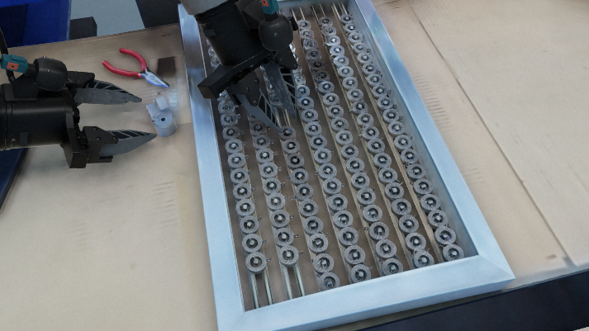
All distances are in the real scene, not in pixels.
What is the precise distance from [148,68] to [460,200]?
0.46 metres

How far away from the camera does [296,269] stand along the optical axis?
0.44m

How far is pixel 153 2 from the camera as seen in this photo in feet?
2.30

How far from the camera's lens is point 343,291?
0.41 metres

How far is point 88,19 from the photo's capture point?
1272mm

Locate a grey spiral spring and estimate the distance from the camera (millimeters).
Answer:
(409, 242), 454 millimeters

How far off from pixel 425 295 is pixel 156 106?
39.8cm

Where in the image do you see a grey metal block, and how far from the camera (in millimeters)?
(165, 128), 544 millimeters

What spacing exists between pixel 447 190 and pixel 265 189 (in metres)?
0.20

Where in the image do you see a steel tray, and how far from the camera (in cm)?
(470, 229), 45.1 cm

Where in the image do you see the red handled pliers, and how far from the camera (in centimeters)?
(153, 78), 60.7 centimeters

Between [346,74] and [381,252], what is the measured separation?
0.851 feet

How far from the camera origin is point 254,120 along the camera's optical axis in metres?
0.54

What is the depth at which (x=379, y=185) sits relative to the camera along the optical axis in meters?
0.50

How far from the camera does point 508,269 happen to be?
0.43m

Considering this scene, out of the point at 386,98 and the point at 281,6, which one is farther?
the point at 281,6

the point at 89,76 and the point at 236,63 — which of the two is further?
the point at 89,76

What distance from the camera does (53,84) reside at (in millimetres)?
429

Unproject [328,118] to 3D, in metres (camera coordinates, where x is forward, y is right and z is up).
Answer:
(0.556, 0.044, 0.061)

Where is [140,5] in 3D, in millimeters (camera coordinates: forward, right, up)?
(701, -255, 264)

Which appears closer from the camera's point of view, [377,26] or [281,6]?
[377,26]
